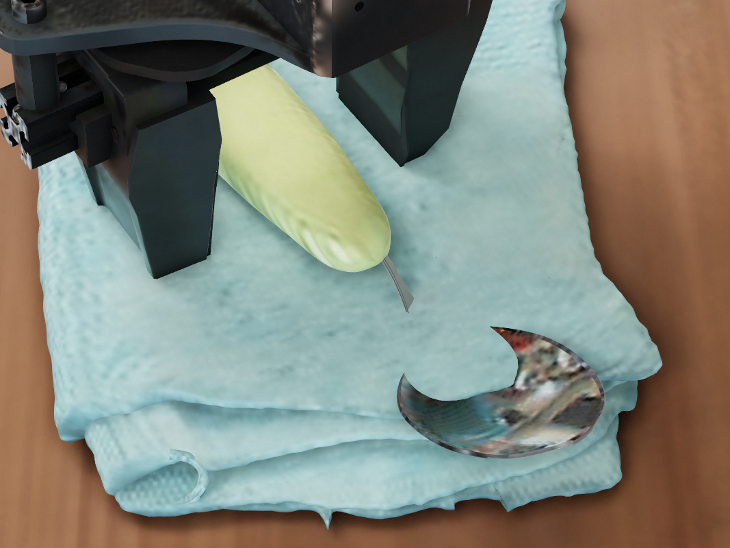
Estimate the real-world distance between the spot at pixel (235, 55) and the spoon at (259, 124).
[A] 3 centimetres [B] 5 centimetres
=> [B]
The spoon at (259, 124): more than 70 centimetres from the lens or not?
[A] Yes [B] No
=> [B]
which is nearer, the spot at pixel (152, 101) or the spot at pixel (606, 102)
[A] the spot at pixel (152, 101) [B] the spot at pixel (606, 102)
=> [A]
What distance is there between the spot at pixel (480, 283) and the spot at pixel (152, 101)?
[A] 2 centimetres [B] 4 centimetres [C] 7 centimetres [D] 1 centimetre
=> [C]
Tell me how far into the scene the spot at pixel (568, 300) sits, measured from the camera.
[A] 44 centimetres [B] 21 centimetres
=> [A]
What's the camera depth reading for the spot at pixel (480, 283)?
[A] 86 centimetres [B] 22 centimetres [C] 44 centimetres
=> [C]
